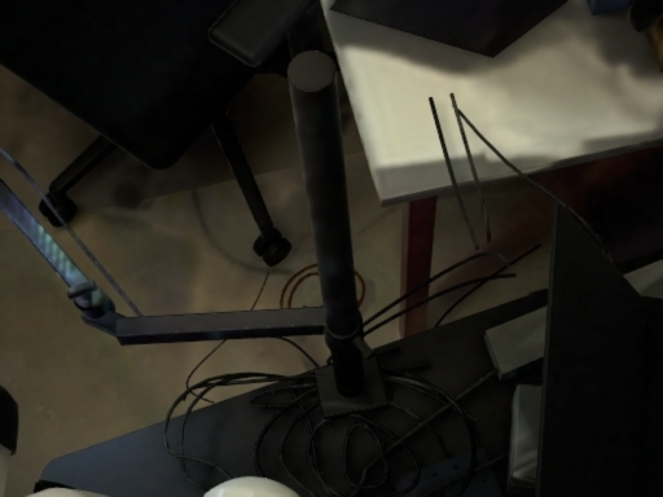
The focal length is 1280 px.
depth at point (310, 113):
90 cm
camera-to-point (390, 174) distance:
164 cm
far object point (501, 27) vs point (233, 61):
point (233, 61)
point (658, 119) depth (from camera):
166 cm
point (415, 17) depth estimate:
173 cm
